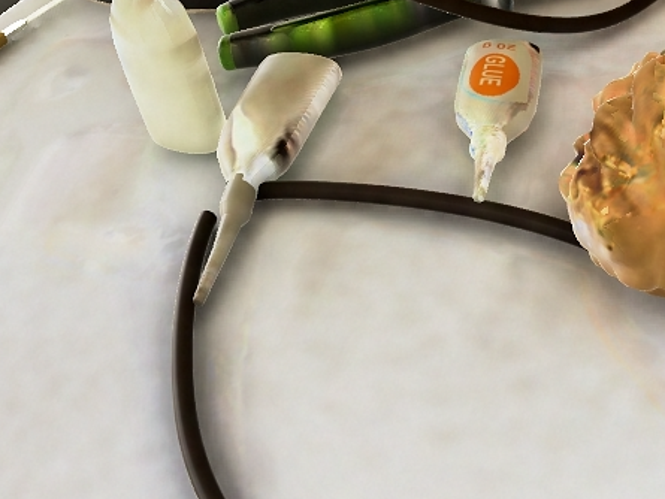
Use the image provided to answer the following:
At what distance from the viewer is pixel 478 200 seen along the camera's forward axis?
0.208m

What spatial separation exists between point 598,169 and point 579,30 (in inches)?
4.64

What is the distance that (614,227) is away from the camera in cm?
16.1

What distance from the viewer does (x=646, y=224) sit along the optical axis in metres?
0.157

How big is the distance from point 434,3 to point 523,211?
0.093 metres

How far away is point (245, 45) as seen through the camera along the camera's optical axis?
282 mm

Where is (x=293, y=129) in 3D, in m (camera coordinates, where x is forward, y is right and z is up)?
(0.245, -0.014, 0.040)

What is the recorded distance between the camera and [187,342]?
7.79 inches

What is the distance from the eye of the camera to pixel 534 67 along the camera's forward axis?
0.241 meters

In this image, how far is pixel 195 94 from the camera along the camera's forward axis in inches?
9.59

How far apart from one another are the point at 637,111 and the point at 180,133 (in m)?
0.162

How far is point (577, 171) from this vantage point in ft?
0.568

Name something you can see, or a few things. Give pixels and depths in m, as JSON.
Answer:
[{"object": "crumpled brown paper ball", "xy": [643, 200], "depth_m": 0.156}]

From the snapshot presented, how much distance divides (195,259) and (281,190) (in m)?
0.036

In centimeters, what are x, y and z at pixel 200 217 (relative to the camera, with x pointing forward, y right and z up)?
(23.2, -4.2, 1.0)
